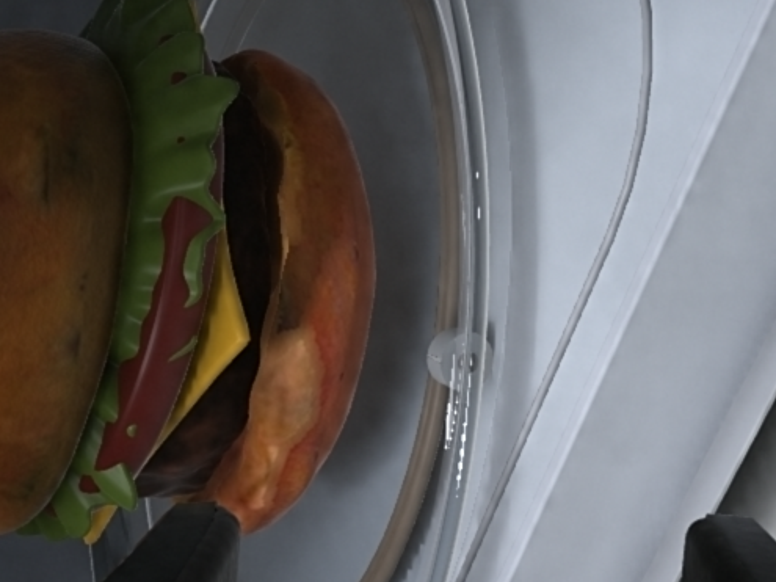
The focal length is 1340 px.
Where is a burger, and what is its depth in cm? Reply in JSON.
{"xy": [207, 215], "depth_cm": 23.8}
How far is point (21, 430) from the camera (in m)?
0.238
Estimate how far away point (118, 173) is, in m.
0.243
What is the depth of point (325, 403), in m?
0.253
